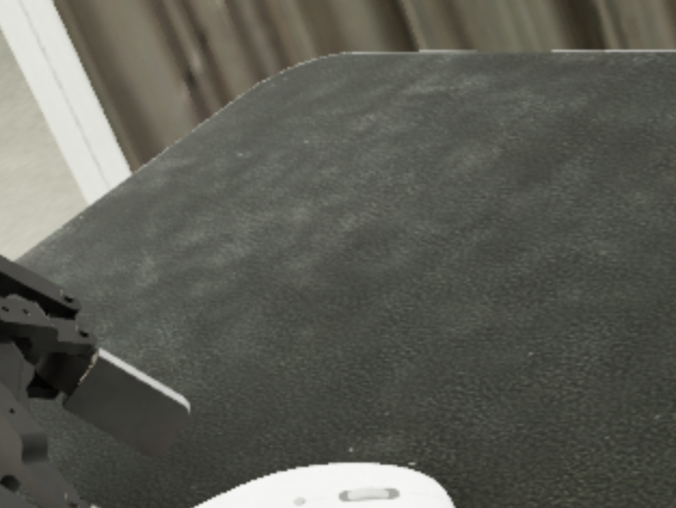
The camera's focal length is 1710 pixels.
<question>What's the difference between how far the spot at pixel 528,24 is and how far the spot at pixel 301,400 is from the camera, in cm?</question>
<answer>59.7</answer>
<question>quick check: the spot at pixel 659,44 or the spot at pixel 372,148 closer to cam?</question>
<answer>spot at pixel 372,148</answer>
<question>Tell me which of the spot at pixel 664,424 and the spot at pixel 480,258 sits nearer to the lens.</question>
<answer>spot at pixel 664,424</answer>
